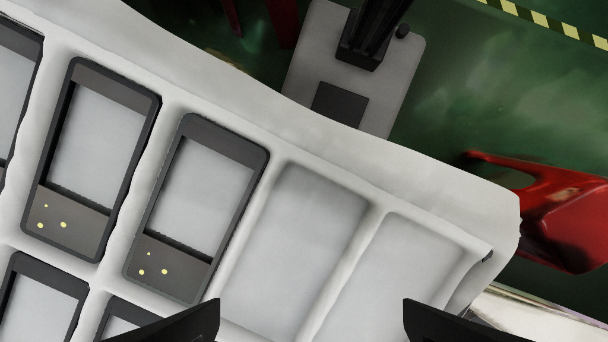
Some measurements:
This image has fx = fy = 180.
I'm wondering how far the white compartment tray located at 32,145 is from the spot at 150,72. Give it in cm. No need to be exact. 12 centimeters
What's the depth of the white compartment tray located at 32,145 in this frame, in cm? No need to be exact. 15 centimeters
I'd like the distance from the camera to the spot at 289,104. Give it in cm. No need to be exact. 13 centimeters
